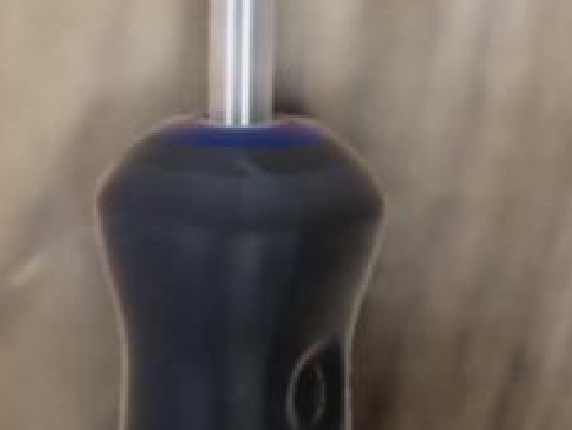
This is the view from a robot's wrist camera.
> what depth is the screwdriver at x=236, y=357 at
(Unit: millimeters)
166 mm
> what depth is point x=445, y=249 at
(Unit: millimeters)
195 mm
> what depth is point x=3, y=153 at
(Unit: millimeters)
187 mm
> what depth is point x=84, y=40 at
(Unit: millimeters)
185 mm
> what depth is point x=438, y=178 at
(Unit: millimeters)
192 mm
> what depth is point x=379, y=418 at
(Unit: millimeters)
199 mm
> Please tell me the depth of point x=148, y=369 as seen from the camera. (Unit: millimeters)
171 mm
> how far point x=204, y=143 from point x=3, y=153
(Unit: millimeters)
30 mm
